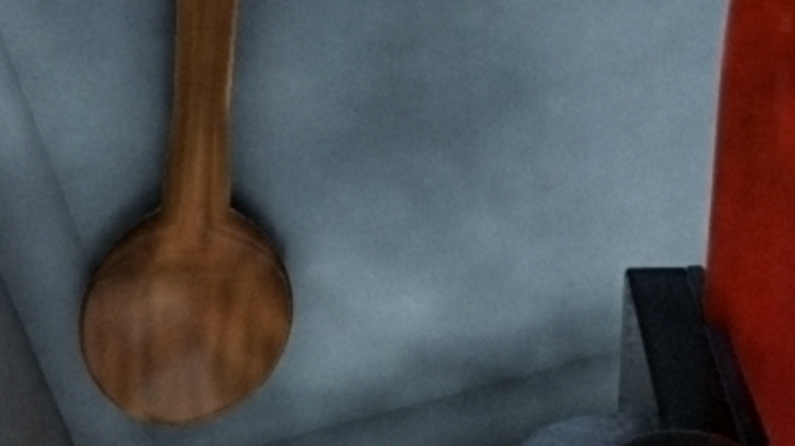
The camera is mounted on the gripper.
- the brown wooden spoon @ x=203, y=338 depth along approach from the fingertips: 17.7 centimetres
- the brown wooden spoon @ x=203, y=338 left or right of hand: Left
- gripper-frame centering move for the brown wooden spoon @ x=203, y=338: Left by 8.2 centimetres and down by 8.0 centimetres
